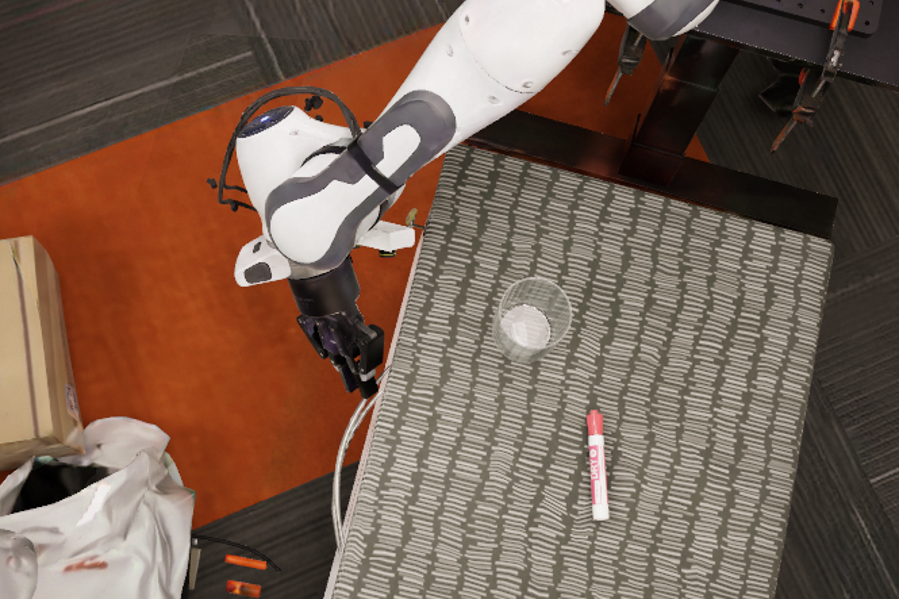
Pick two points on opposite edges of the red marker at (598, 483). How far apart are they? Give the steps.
Real size ≈ 9.4 cm
Edges: (596, 435), (601, 520)
Size in the image = sqrt((601 - 596)^2 + (520 - 435)^2) = 85 px
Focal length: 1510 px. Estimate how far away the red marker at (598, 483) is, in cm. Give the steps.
Depth = focal length * real size / size in the image = 1510 * 9.4 / 85 = 167.0 cm
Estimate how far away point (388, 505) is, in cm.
166.8
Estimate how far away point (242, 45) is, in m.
2.43
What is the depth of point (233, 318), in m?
2.31
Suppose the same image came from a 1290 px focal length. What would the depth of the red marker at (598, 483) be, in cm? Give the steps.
Depth = focal length * real size / size in the image = 1290 * 9.4 / 85 = 142.7 cm
